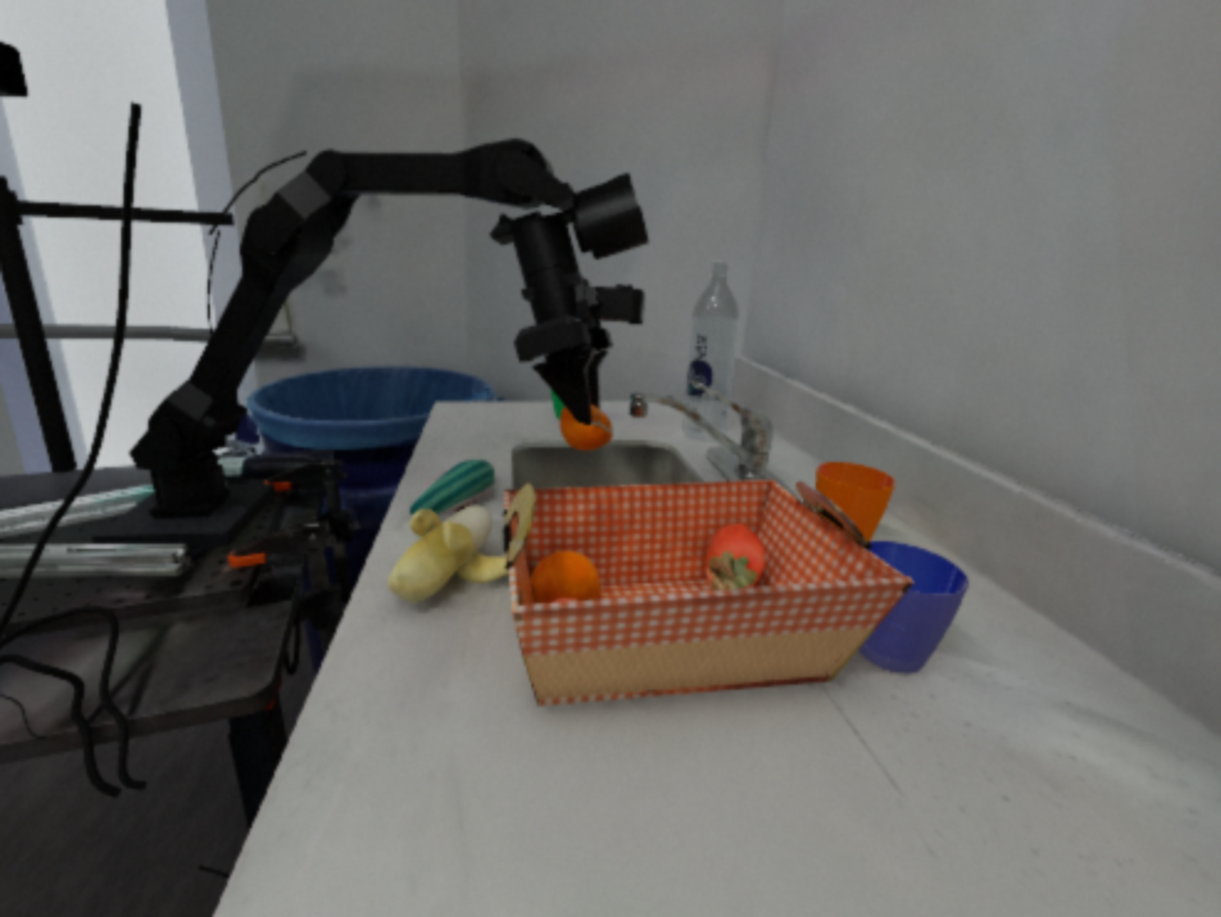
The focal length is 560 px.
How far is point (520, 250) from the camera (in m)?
0.553
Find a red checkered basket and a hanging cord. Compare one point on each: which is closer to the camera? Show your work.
Red checkered basket: pixel (656, 641), depth ≈ 37.3 cm
Hanging cord: pixel (77, 685), depth ≈ 43.1 cm
Comparison: 37.3 < 43.1
Closer: red checkered basket
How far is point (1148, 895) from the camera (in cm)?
28.7
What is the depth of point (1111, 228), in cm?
47.4
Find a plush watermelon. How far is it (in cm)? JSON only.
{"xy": [443, 498], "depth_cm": 66.0}
